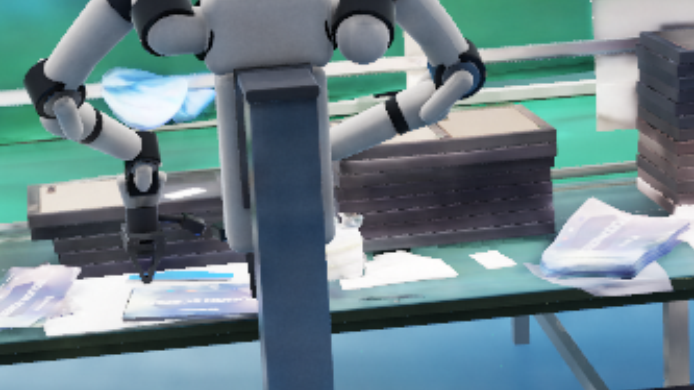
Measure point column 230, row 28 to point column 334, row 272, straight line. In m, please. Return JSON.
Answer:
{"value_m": 0.71}
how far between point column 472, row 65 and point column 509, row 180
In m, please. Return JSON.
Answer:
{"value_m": 0.52}
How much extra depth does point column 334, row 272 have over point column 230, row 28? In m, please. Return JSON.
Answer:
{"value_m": 0.58}
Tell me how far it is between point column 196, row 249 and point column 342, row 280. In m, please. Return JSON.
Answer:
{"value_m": 0.29}
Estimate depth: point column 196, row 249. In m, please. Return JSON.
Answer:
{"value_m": 4.03}
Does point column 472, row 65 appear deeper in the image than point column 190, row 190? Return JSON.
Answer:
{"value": false}
